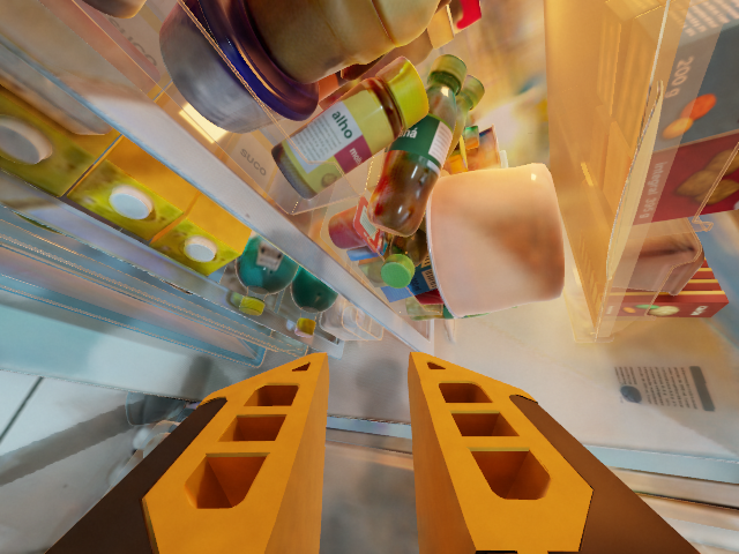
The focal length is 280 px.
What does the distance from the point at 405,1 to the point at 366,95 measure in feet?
0.23

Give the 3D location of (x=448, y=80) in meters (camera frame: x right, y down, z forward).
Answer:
(0.068, -0.169, 0.238)

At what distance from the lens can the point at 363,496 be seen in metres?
0.43

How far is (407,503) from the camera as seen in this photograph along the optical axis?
1.301ft

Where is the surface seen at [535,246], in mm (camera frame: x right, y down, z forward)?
(135, -25, 226)

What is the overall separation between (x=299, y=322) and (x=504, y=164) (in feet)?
1.36

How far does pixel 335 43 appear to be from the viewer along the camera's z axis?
14.7 cm

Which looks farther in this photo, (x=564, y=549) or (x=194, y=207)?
(x=194, y=207)

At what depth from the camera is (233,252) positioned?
347 mm

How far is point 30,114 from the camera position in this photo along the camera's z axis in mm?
213

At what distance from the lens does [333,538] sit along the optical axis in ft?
1.34

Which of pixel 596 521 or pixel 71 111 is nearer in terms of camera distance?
pixel 596 521

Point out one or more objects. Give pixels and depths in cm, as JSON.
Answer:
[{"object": "peach-pink rounded container", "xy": [504, 239], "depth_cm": 23.4}]

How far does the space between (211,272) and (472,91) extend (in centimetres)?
37.3

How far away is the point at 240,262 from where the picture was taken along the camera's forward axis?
376 mm

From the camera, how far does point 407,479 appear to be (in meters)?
0.42

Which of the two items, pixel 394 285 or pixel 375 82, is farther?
pixel 394 285

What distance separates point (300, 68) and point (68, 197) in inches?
10.92
